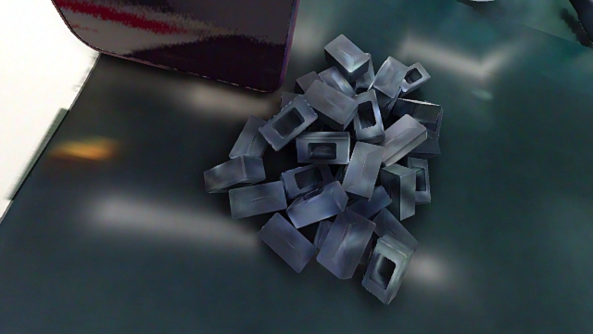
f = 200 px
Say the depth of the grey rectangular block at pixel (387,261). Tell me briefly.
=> The grey rectangular block at pixel (387,261) sits about 74 mm away.
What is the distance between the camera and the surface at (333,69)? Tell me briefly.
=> Somewhere near 94 mm.
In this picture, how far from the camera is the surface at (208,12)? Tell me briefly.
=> 67 mm, roughly.
